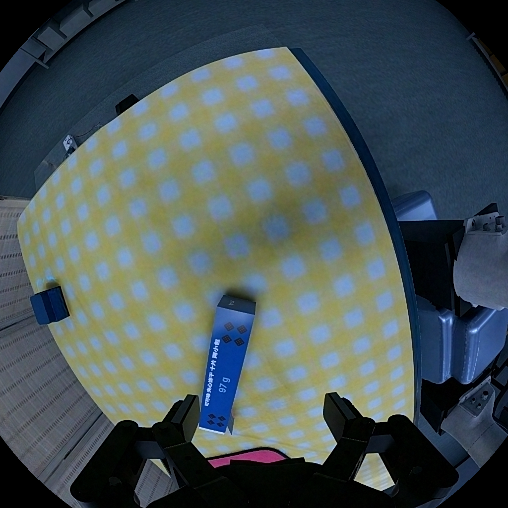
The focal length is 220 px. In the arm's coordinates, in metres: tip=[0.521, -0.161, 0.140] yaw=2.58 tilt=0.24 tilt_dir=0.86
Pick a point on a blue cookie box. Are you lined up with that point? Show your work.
Blue cookie box: at (215, 416)
Going straight down, the gripper lands at: (262, 314)
Gap right in the image ≈ -0.072 m
Gap up in the image ≈ -0.168 m
Image right, in the arm's axes = (cos(yaw), sin(yaw)) = (cos(2.58), sin(2.58)) = (-0.846, 0.533)
Image up, in the arm's axes = (-sin(yaw), cos(yaw)) = (-0.533, -0.846)
Move = gap right × image right + gap up × image up = -0.072 × (-0.846, 0.533) + (-0.168) × (-0.533, -0.846) = (0.150, 0.104) m
Target = tip + move = (0.521, -0.161) + (0.150, 0.104) = (0.671, -0.057) m
Distance to move = √(0.150² + 0.104²) = 0.183 m
Lined up (within 0.02 m)? 0.183 ≥ 0.02, so no
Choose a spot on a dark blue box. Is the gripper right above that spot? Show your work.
Dark blue box: at (45, 308)
Going straight down, the gripper lands at: (262, 314)
Gap right in the image ≈ -0.396 m
Gap up in the image ≈ -0.011 m, after correcting for the viewing angle (in raw pixels, the point is above the landing spot)
Image right, in the arm's axes = (cos(yaw), sin(yaw)) = (cos(2.58), sin(2.58)) = (-0.846, 0.533)
Image up, in the arm's axes = (-sin(yaw), cos(yaw)) = (-0.533, -0.846)
Move = gap right × image right + gap up × image up = -0.396 × (-0.846, 0.533) + (-0.011) × (-0.533, -0.846) = (0.341, -0.202) m
Target = tip + move = (0.521, -0.161) + (0.341, -0.202) = (0.862, -0.363) m
Distance to move = √(0.341² + (-0.202)²) = 0.396 m
Lined up (within 0.02 m)? 0.396 ≥ 0.02, so no
